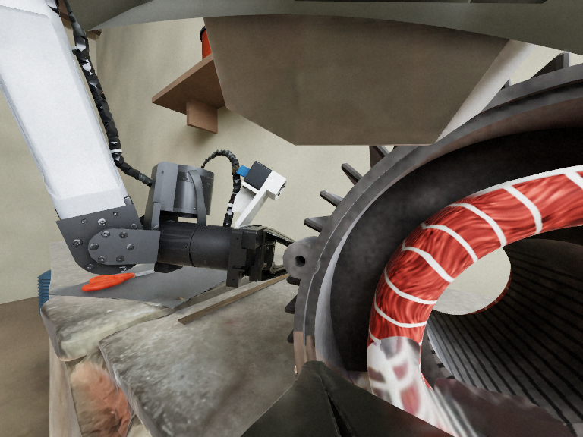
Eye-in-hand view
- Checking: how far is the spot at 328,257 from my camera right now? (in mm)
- 104 mm
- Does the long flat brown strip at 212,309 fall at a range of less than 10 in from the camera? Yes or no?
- No
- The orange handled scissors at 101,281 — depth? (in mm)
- 486 mm
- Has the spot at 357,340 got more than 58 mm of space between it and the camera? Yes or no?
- Yes
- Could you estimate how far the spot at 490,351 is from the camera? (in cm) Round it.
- 16 cm
